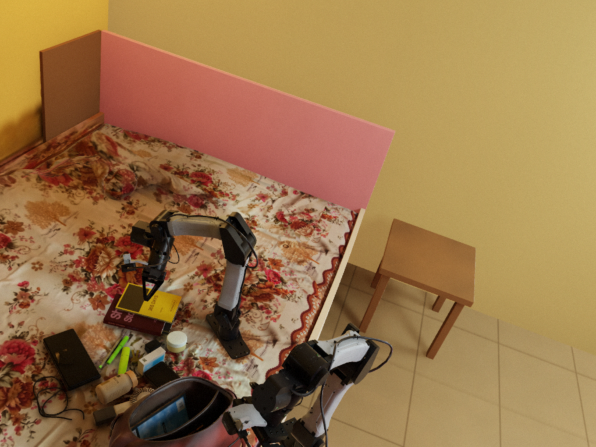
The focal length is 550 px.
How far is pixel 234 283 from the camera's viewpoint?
1661 millimetres

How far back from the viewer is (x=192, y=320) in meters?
1.870

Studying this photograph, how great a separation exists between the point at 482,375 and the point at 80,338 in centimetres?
173.2

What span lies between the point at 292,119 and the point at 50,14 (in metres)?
1.060

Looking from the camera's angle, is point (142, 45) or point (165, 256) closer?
point (165, 256)

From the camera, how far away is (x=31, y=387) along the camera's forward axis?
4.994 ft

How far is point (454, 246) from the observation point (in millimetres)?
2539

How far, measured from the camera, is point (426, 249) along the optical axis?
246.9 cm

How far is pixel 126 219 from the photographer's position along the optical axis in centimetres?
212.1

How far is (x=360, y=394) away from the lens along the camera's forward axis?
88.79 inches

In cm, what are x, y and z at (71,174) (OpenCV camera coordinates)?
(-91.6, -19.6, 223.8)

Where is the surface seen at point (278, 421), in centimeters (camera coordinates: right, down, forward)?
(-4.1, 41.4, 115.6)

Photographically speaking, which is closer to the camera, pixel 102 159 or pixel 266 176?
pixel 102 159

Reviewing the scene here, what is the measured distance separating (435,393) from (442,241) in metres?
0.673

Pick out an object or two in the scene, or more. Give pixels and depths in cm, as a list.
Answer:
- yellow paperback [169,302]: 184.2 cm
- supplement bottle [114,391]: 152.1 cm
- purple covered book [113,318]: 174.1 cm
- black wallet [64,344]: 162.1 cm
- black cable [38,405]: 147.8 cm

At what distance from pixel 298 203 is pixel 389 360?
2.643 ft

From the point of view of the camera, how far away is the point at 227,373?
1.695 meters

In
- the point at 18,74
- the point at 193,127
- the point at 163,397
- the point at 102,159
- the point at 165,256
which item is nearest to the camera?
the point at 163,397
